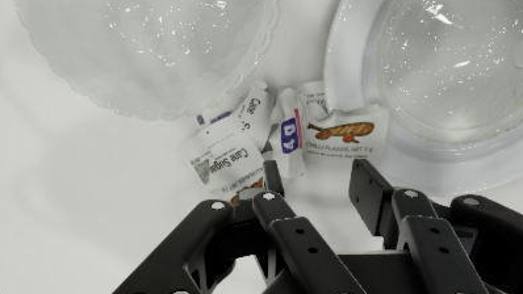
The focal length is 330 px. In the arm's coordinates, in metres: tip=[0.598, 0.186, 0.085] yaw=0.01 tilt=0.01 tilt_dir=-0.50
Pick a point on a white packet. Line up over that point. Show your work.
White packet: at (284, 155)
Spot straight below the gripper: (298, 145)
Gap right in the picture ≈ -0.009 m
Gap up in the picture ≈ -0.005 m
Picture right, in the arm's axes = (cos(yaw), sin(yaw)) = (cos(0.01), sin(0.01)) = (1.000, 0.010)
Picture up, in the arm's axes = (-sin(yaw), cos(yaw)) = (-0.010, 1.000)
Move = gap right * picture right + gap up * picture up = -0.009 * (1.000, 0.010) + (-0.005) * (-0.010, 1.000) = (-0.009, -0.005) m
Goal = tip + move = (0.598, 0.186) + (-0.009, -0.005) = (0.589, 0.181) m
Length of the move = sqrt((-0.009)^2 + (-0.005)^2) = 0.010 m
Lined up before moving (within 0.02 m)? 0.010 < 0.02, so yes
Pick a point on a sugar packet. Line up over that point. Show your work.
Sugar packet: at (256, 124)
Spot straight below the gripper: (298, 145)
Gap right in the picture ≈ -0.026 m
Gap up in the picture ≈ 0.011 m
Picture right, in the arm's axes = (cos(yaw), sin(yaw)) = (cos(0.01), sin(0.01)) = (1.000, 0.010)
Picture up, in the arm's axes = (-sin(yaw), cos(yaw)) = (-0.010, 1.000)
Move = gap right * picture right + gap up * picture up = -0.026 * (1.000, 0.010) + 0.011 * (-0.010, 1.000) = (-0.026, 0.011) m
Goal = tip + move = (0.598, 0.186) + (-0.026, 0.011) = (0.572, 0.197) m
Length of the move = sqrt((-0.026)^2 + 0.011^2) = 0.028 m
Lined up before moving (within 0.02 m)? 0.028 >= 0.02, so no
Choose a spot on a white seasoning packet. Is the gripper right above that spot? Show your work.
White seasoning packet: at (343, 146)
Spot straight below the gripper: (298, 145)
Gap right in the picture ≈ 0.032 m
Gap up in the picture ≈ -0.005 m
Picture right, in the arm's axes = (cos(yaw), sin(yaw)) = (cos(0.01), sin(0.01)) = (1.000, 0.010)
Picture up, in the arm's axes = (-sin(yaw), cos(yaw)) = (-0.010, 1.000)
Move = gap right * picture right + gap up * picture up = 0.032 * (1.000, 0.010) + (-0.005) * (-0.010, 1.000) = (0.032, -0.005) m
Goal = tip + move = (0.598, 0.186) + (0.032, -0.005) = (0.630, 0.181) m
Length of the move = sqrt(0.032^2 + (-0.005)^2) = 0.032 m
Lined up (within 0.02 m)? 0.032 >= 0.02, so no
